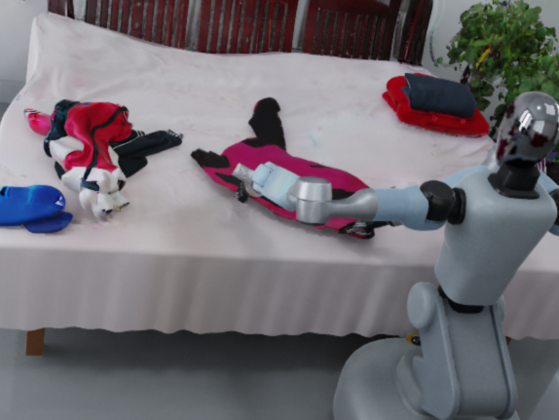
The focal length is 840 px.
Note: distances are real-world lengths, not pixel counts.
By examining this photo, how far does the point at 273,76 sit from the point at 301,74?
0.14 metres

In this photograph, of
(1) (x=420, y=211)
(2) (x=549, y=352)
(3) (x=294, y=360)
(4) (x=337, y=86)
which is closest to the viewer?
(1) (x=420, y=211)

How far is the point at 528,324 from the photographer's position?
302.5cm

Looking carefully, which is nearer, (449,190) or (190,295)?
(449,190)

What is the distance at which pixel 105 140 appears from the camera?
9.211 feet

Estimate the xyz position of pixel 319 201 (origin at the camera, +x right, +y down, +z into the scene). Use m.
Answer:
(0.102, -0.022, 2.126)

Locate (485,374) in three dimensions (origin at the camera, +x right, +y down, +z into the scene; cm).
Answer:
(59.0, 47.2, 240.3)

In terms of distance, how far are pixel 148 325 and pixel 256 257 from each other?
0.42 metres

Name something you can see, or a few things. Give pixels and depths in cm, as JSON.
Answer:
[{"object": "folded red garment", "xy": [481, 128], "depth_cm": 348.4}, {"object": "folded dark grey garment", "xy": [428, 88], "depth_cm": 345.4}, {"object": "leafy green plant", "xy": [503, 37], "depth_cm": 352.0}]

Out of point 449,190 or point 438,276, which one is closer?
point 449,190

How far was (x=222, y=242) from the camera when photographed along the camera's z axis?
8.590 ft

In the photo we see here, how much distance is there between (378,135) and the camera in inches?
133.19

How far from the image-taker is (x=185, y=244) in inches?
101.11

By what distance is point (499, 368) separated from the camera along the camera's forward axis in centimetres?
242.5

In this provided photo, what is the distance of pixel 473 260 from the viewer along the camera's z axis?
2324 millimetres

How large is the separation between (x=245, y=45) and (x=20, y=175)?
4.889 feet

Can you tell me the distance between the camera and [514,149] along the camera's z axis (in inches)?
86.62

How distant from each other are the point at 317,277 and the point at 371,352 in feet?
1.00
